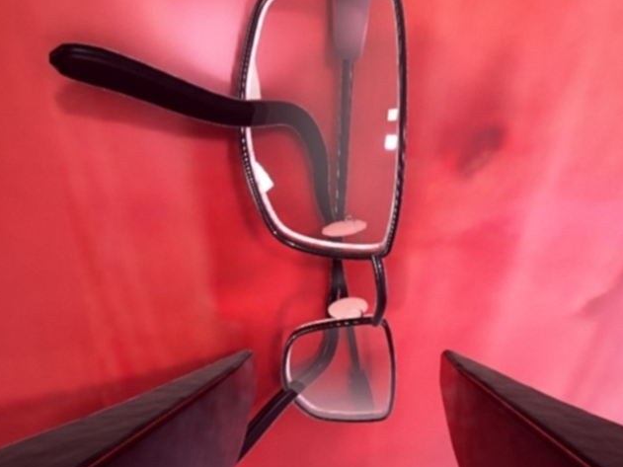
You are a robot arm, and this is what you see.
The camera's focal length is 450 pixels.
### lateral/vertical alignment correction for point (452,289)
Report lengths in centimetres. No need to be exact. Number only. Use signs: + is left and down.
(-3, -1)

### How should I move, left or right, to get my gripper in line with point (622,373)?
right

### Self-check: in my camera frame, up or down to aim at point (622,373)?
down

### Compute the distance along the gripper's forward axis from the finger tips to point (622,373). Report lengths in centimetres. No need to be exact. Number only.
9

